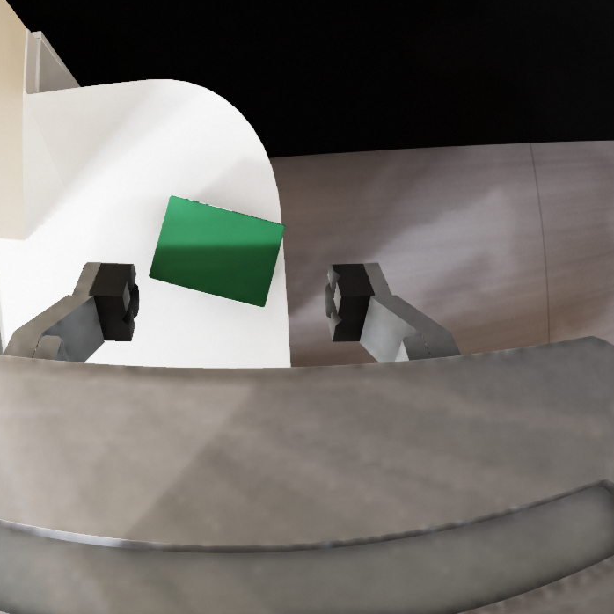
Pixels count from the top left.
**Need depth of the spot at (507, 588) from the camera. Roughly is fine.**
The depth is 6 cm.

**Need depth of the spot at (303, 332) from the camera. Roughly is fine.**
The depth is 76 cm.

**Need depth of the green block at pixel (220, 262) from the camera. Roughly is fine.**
The depth is 14 cm.

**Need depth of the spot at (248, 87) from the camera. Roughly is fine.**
The depth is 69 cm.

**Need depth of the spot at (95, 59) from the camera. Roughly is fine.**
The depth is 63 cm.

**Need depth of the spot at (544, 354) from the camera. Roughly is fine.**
The depth is 10 cm.

